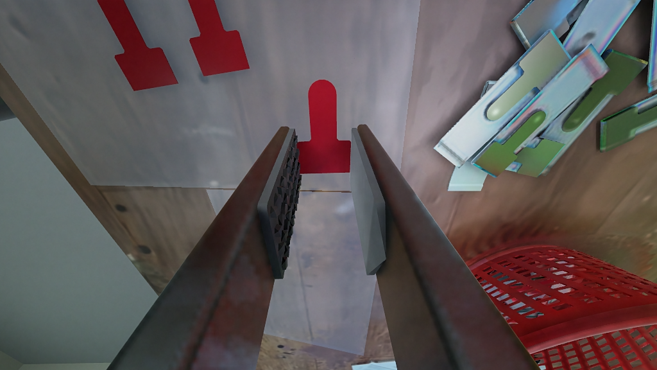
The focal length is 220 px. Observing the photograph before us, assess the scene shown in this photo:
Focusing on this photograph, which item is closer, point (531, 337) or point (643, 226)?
point (531, 337)

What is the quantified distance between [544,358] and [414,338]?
29.2cm

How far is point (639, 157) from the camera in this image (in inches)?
5.31

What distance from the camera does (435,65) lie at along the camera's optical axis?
10.4cm

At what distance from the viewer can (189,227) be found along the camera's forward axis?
154 millimetres

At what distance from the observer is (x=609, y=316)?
102 mm

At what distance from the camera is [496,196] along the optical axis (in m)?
0.148

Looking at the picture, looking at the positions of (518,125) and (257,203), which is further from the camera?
(518,125)

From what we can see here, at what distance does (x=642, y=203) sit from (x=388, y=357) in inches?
11.25

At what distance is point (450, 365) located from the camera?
22 mm

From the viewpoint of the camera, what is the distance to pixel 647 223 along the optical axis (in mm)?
166

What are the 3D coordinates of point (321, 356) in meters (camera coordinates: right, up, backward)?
(-0.009, -0.217, -0.275)

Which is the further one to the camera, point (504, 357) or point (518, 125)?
point (518, 125)

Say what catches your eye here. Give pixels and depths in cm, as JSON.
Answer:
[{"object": "flat rectangular tag", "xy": [496, 160], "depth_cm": 12.2}, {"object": "red plastic basket", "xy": [641, 309], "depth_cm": 10.0}]

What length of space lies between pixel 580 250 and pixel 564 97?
15.4cm

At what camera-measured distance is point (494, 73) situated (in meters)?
0.107

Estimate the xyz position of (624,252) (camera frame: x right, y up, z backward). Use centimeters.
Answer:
(25.0, -5.7, -18.4)

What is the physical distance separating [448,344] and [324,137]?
74mm
